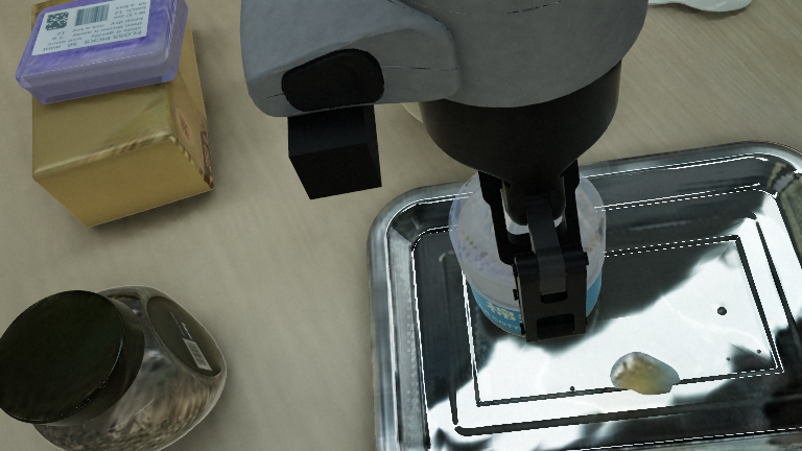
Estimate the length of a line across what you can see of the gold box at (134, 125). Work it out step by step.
Actual size ~ 11.9 cm
Edge pixels: (32, 157), (203, 104)
Size in pixels = sqrt((203 - 32)**2 + (157 - 104)**2) = 179 px
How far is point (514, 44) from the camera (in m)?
0.22
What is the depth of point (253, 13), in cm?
25.1
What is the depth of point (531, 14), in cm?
20.9
